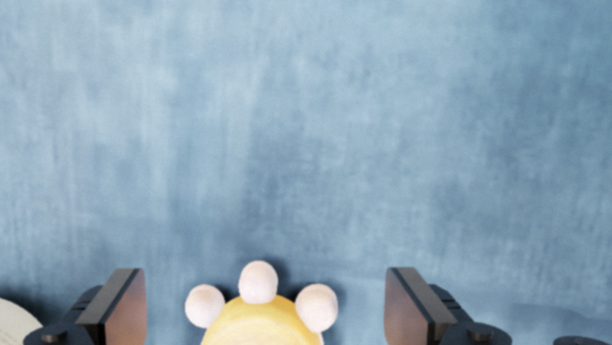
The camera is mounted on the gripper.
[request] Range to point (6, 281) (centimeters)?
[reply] Somewhere near 20.1 centimeters.
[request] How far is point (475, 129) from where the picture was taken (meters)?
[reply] 0.188 meters or so.
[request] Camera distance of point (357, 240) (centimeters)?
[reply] I'd say 19.7 centimeters.
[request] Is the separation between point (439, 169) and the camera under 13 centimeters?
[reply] no
